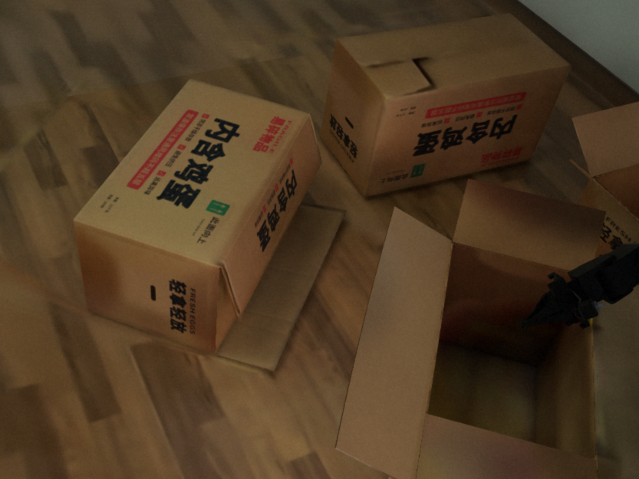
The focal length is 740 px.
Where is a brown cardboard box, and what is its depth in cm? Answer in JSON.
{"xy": [408, 125], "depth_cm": 202.5}
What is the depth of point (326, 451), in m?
1.61
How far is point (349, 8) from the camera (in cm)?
293.9
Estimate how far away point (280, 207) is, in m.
1.78
